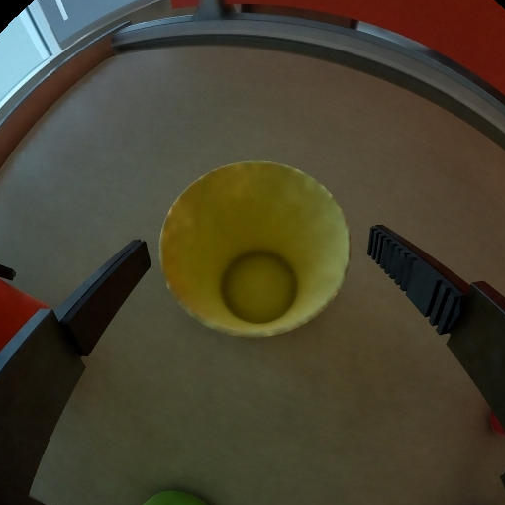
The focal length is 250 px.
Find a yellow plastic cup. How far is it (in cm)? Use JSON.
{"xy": [230, 232], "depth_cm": 14.5}
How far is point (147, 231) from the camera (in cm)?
18.7
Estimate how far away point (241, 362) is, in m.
0.157
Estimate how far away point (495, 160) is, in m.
0.228
